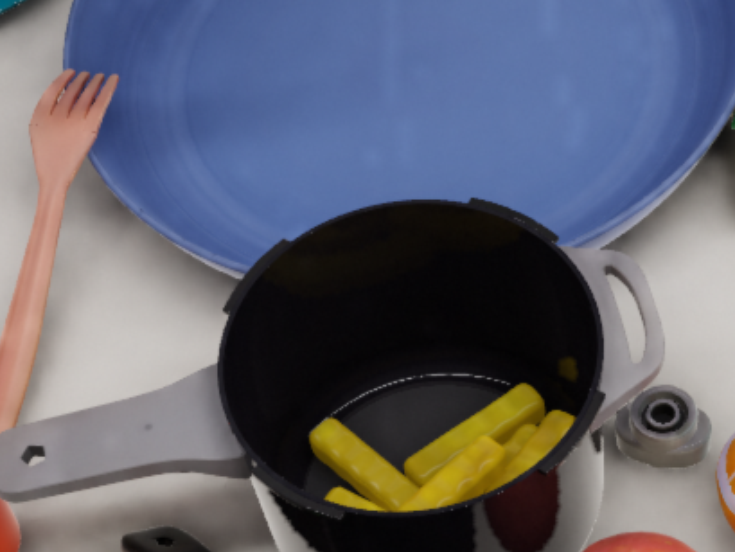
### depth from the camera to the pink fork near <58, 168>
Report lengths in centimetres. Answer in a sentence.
The pink fork near <58, 168> lies at roughly 75.8 cm from the camera.

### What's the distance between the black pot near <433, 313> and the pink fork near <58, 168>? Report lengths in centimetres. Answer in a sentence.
The pink fork near <58, 168> lies at a distance from the black pot near <433, 313> of about 14.6 cm.

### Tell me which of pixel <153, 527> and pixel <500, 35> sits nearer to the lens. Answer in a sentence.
Of pixel <153, 527> and pixel <500, 35>, the camera is closer to pixel <153, 527>.

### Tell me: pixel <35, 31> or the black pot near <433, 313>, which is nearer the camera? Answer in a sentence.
Of pixel <35, 31> and the black pot near <433, 313>, nearest the camera position is the black pot near <433, 313>.

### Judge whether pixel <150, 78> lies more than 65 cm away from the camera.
yep

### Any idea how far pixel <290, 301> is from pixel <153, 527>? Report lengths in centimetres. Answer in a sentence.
The 3D distance between pixel <290, 301> and pixel <153, 527> comes to 8.8 cm.

